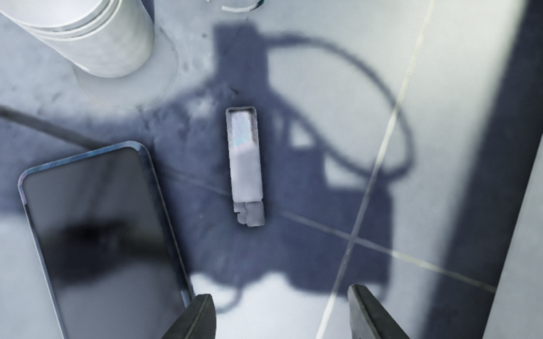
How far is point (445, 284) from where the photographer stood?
197 millimetres

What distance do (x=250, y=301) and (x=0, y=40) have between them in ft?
0.77

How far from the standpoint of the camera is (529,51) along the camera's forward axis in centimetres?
21.2

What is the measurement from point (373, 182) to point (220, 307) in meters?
0.14

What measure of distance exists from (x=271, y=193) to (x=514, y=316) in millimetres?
180

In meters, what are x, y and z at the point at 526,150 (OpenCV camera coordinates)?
(0.194, -0.015, 0.208)

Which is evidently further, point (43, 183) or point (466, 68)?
point (466, 68)

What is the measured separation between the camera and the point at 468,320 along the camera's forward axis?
0.650 feet

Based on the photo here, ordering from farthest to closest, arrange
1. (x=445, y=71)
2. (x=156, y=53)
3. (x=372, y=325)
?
(x=445, y=71) → (x=156, y=53) → (x=372, y=325)

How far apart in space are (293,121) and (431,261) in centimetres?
14.2

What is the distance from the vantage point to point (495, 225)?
0.20 m

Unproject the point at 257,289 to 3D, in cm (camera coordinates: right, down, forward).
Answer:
(-1.0, 8.1, 18.4)

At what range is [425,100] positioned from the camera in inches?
7.95

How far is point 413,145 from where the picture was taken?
19.9cm

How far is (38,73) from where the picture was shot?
0.18 m

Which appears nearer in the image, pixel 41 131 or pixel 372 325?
pixel 372 325

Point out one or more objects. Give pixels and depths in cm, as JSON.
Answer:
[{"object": "silver lighter", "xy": [241, 182], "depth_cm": 17.5}, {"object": "thin curved strip", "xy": [261, 2], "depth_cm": 19.0}]

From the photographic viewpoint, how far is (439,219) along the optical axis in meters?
0.20
